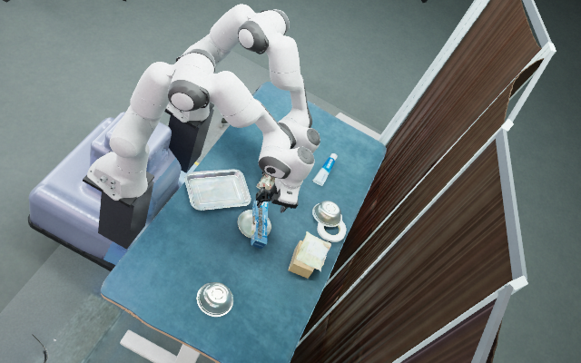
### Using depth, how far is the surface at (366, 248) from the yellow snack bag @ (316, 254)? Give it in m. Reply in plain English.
Around 0.24 m, point to point.

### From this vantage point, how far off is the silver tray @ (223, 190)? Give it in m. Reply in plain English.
Somewhere near 2.26 m.

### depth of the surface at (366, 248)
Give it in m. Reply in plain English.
Depth: 2.24 m.

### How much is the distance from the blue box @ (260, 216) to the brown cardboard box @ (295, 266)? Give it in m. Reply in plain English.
The distance is about 0.24 m.

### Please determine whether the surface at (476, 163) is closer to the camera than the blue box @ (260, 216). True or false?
true

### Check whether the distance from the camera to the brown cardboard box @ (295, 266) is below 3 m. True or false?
true

